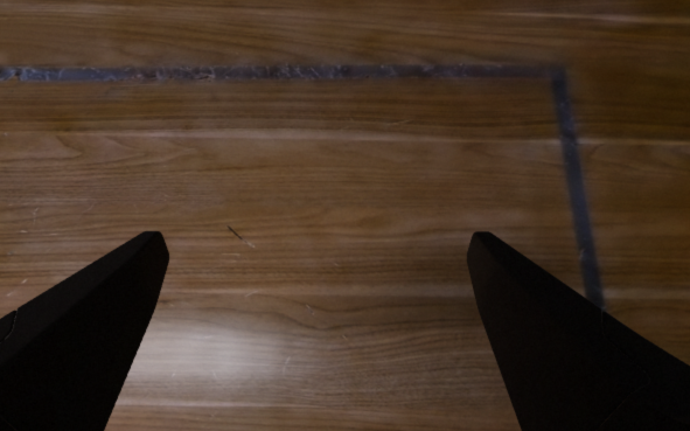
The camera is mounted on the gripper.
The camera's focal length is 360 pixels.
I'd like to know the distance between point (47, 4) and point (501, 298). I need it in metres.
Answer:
0.62m
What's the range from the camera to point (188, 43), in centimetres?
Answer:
44cm
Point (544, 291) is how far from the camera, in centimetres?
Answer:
7cm
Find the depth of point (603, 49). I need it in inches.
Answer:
18in
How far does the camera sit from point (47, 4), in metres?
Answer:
0.44m
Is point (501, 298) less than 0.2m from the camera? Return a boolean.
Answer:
true
